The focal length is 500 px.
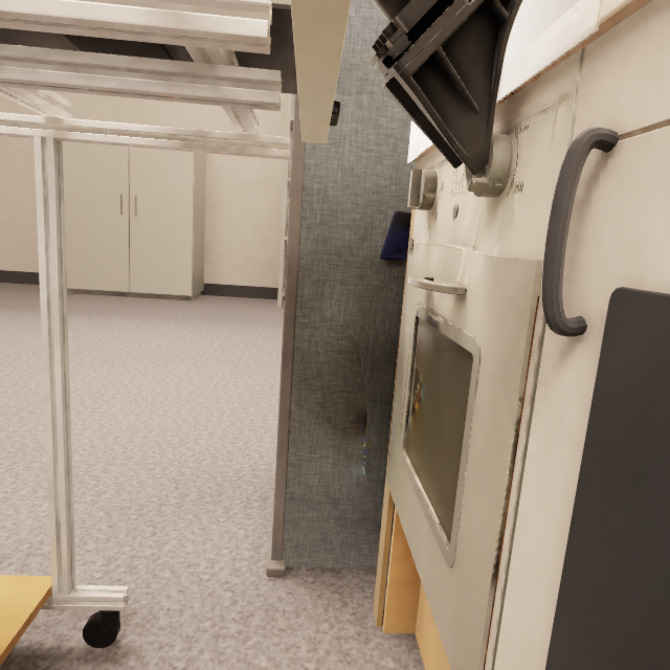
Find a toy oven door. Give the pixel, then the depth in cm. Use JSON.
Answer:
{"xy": [458, 334], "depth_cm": 39.2}

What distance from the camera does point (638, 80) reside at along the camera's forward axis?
20.0cm

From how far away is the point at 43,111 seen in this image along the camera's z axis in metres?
0.492

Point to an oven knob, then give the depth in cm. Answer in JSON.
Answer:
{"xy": [492, 180], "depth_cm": 32.1}

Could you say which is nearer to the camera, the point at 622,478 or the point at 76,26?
the point at 622,478

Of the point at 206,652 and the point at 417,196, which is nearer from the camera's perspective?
the point at 417,196

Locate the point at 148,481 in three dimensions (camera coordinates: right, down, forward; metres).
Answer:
(-0.392, 0.306, 1.039)

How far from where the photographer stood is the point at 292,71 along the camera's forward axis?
1.227 feet

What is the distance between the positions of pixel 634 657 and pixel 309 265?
0.583 meters

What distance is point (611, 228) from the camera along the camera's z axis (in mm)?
211

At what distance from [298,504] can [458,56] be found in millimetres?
655

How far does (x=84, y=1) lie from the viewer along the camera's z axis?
8.09 inches

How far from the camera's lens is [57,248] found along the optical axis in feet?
1.719

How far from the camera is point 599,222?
0.723ft

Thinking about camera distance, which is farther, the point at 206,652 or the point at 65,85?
the point at 206,652

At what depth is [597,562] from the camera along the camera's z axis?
204 mm

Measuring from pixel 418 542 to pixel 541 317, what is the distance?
29.9cm

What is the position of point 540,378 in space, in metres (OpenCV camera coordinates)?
(0.110, 0.023, 0.265)

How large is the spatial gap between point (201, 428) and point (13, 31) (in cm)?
110.9
